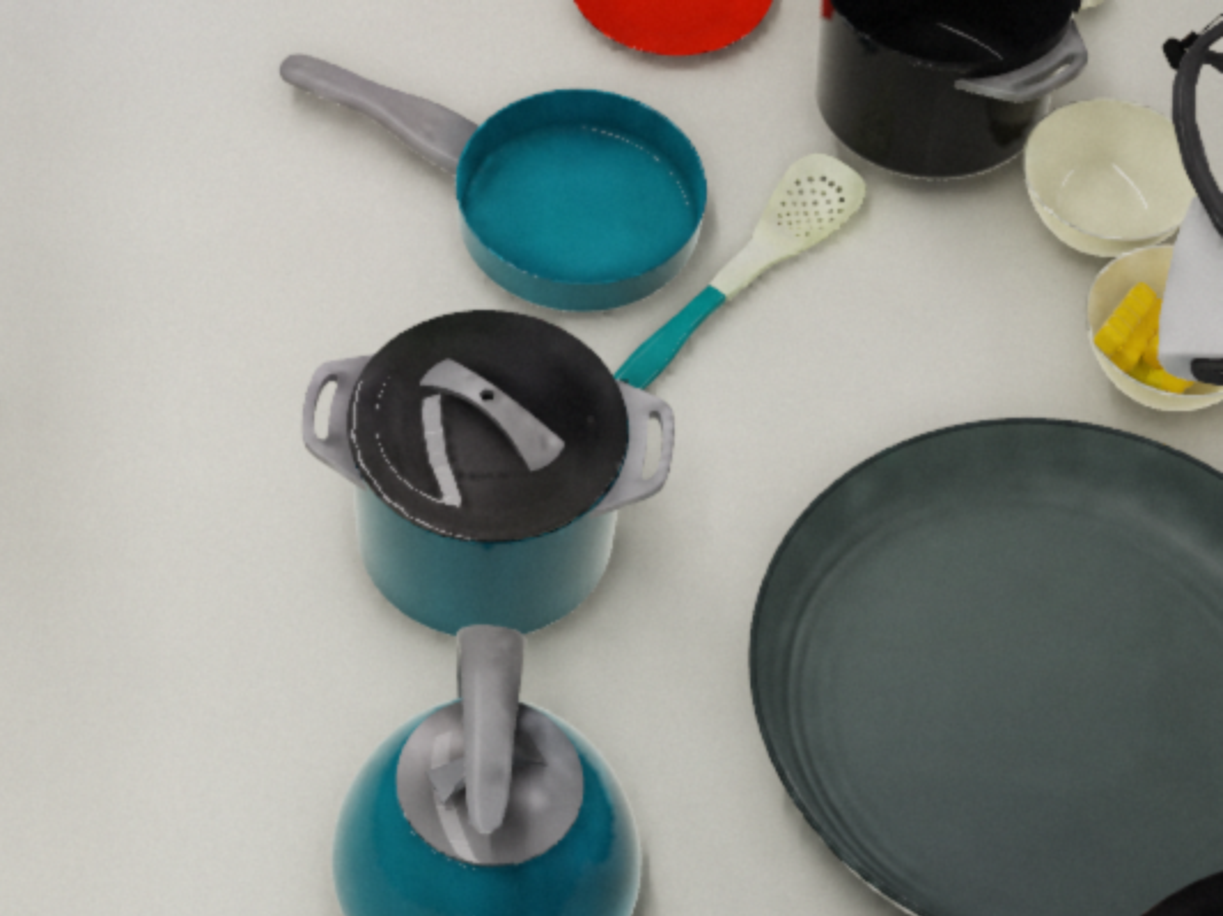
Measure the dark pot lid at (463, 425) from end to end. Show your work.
Real span ≈ 11.3 cm
Opposite edges: (346, 425), (628, 425)
Apparent span = 628 - 346 = 282 px
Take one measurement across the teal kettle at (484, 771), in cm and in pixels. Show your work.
Real span ≈ 10.0 cm
Opposite edges: (355, 771), (614, 771)
Apparent span = 614 - 355 = 259 px
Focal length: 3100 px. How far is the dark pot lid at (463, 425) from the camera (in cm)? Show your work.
Depth = focal length * real span / apparent span = 3100 * 11.3 / 282 = 124.2 cm
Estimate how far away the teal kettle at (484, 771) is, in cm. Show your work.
Depth = focal length * real span / apparent span = 3100 * 10.0 / 259 = 119.7 cm
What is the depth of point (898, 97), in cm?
137.3
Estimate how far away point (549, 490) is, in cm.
122.2
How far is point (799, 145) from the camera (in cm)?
143.9
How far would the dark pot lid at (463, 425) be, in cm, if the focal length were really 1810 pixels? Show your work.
Depth = focal length * real span / apparent span = 1810 * 11.3 / 282 = 72.5 cm
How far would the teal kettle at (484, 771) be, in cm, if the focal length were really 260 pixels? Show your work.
Depth = focal length * real span / apparent span = 260 * 10.0 / 259 = 10.0 cm
